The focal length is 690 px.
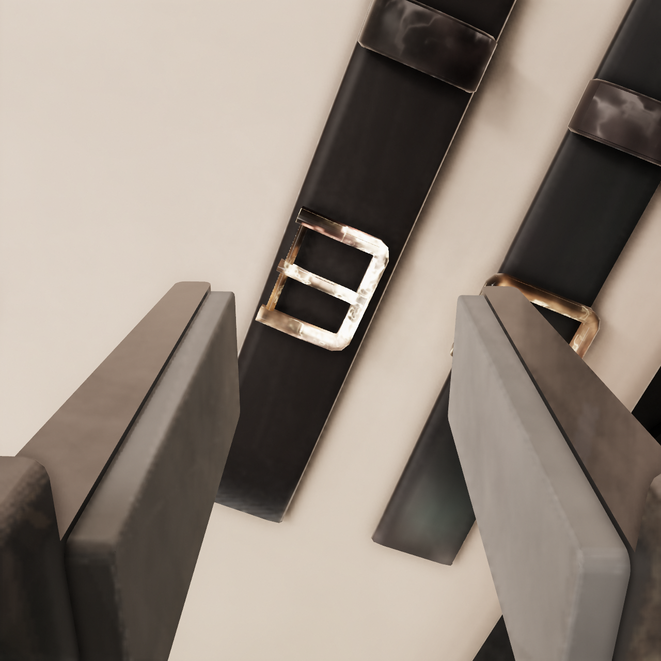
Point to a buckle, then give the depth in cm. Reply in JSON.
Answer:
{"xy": [361, 297], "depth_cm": 13.0}

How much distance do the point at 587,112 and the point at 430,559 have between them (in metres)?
0.101

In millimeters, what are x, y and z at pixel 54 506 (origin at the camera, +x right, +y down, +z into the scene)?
(-17, 11, 43)

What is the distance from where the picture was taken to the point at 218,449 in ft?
0.247

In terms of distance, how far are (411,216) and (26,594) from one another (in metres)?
0.104

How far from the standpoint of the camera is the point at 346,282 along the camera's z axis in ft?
0.438

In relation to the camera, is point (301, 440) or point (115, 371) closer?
point (115, 371)

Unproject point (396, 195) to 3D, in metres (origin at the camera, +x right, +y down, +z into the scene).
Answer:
(0.012, -0.025, 0.127)

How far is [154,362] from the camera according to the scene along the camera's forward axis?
0.208ft

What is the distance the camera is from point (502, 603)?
59 mm

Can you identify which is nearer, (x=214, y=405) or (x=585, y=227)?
(x=214, y=405)

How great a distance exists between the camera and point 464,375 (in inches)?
3.11

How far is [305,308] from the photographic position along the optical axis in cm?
13.6

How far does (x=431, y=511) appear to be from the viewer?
15.3 cm

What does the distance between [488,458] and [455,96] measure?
0.250ft

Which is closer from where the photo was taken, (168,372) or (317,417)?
(168,372)

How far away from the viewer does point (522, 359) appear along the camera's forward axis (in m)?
0.065

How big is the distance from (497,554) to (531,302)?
0.266 ft
